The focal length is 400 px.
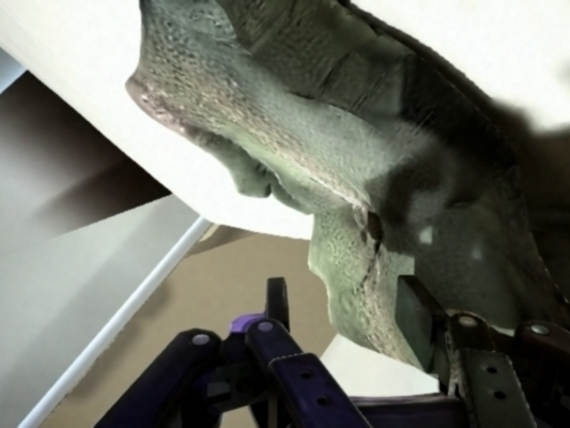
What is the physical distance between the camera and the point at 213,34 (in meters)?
0.151

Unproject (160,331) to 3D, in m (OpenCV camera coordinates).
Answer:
(-0.482, 0.455, 1.561)

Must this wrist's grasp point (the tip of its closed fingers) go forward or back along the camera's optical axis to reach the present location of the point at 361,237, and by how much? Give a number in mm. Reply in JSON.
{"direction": "forward", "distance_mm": 50}

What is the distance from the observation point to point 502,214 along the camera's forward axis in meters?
0.154

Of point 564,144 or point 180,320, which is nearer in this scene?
point 564,144

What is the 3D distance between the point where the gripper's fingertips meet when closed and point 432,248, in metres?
0.042

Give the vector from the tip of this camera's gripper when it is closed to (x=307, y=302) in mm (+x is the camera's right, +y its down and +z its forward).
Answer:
(77, 360, 1619)

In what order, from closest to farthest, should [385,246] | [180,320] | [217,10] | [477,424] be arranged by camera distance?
[477,424]
[217,10]
[385,246]
[180,320]

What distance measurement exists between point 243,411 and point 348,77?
69.84 inches

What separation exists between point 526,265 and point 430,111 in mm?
69

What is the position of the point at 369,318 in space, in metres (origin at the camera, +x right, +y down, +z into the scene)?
(0.044, 0.054, 0.208)

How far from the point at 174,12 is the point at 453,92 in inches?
4.33

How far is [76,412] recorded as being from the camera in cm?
145.4

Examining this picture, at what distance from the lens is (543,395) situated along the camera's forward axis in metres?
0.115

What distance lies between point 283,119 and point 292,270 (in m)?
1.619

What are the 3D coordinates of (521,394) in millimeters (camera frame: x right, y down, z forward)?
(50, 38, 85)

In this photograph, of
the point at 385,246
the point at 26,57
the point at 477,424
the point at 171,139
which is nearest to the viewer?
the point at 477,424

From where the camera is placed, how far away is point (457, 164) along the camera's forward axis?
152 mm

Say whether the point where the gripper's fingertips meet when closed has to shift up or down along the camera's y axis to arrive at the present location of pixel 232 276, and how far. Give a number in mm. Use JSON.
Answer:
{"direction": "down", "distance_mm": 227}

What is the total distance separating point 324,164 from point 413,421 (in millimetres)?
117

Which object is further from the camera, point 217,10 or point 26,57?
point 26,57

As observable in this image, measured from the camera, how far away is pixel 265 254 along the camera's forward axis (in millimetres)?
1717

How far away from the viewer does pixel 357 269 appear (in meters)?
0.219

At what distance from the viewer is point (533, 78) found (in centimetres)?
14.9

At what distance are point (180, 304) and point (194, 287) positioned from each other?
0.275 feet

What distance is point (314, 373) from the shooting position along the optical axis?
92 millimetres

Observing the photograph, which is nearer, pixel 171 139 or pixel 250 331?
pixel 250 331
